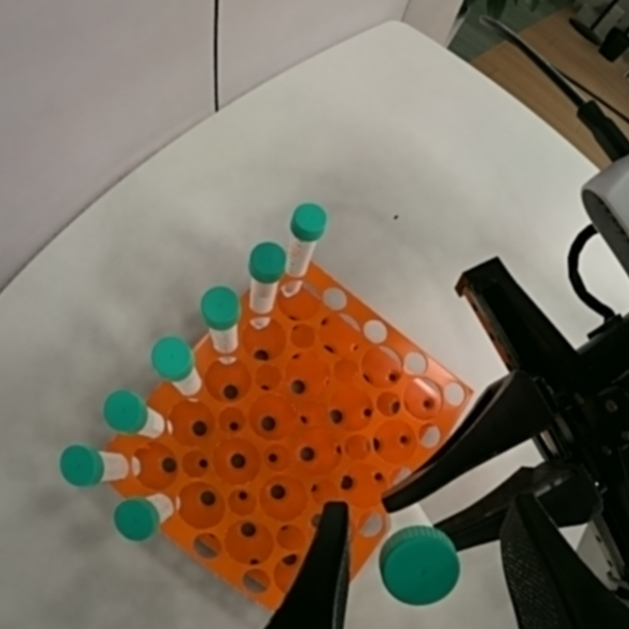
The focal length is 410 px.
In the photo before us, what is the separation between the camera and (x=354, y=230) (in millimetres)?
375

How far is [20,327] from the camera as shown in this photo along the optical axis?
0.956 feet

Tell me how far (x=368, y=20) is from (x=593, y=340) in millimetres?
560

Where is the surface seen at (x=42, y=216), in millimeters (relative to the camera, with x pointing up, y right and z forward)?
(83, -248, 310)

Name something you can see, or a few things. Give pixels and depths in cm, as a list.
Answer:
- orange test tube rack (281, 351): 31.6 cm

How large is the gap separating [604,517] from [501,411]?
7.6 cm

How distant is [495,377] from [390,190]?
8.32 inches

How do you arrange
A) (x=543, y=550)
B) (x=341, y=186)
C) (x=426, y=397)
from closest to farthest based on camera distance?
(x=543, y=550), (x=426, y=397), (x=341, y=186)

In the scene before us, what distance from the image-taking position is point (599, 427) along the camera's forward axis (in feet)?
0.402

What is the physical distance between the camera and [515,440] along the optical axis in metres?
0.130

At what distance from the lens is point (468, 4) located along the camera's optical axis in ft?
2.888

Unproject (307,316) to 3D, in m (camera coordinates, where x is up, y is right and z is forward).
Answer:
(-0.002, -0.006, 0.329)

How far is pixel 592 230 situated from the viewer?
166 mm

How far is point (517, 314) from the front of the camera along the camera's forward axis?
0.155 m

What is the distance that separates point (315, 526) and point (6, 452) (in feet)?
0.830

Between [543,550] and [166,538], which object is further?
[166,538]

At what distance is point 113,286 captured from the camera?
12.55 inches

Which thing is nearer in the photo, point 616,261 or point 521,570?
point 521,570
